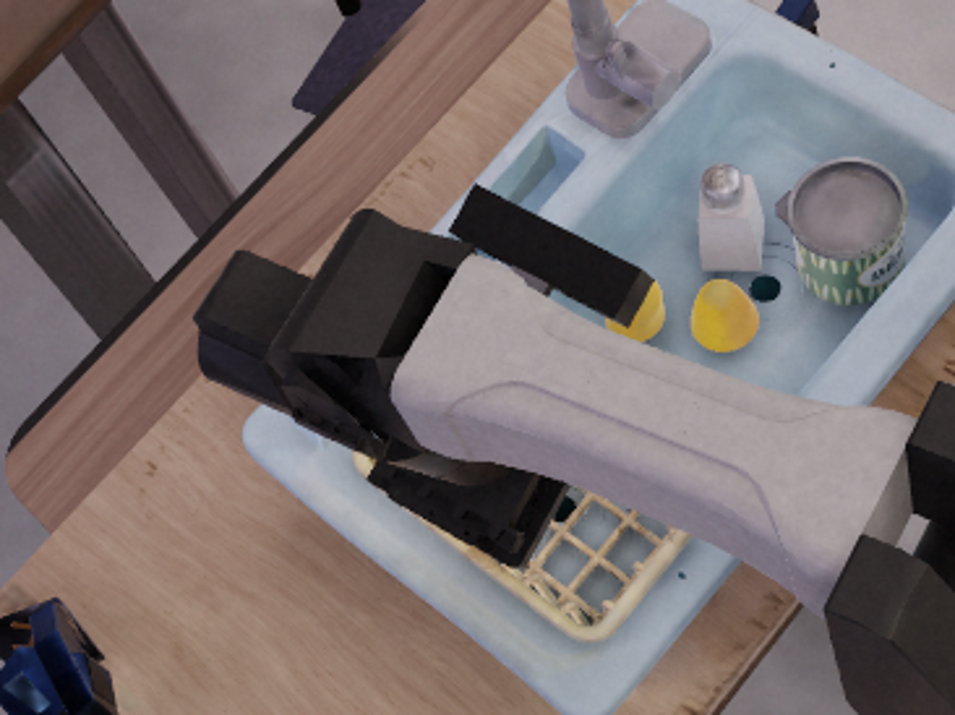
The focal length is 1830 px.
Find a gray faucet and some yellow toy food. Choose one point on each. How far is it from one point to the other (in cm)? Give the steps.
Gray faucet: at (643, 76), depth ≈ 101.4 cm
Yellow toy food: at (713, 322), depth ≈ 103.0 cm
Offset in the image plane ≈ 14.1 cm
Depth offset = 103.0 − 101.4 = 1.6 cm
Total distance = √(offset in the image plane² + depth offset²) = √(14.1² + 1.6²) = 14.2 cm
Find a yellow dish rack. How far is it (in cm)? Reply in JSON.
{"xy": [617, 611], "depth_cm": 92.8}
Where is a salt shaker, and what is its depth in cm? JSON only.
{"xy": [729, 204], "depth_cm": 101.5}
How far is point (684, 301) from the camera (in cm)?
107.0
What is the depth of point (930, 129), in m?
1.022
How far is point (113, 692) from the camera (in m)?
1.029
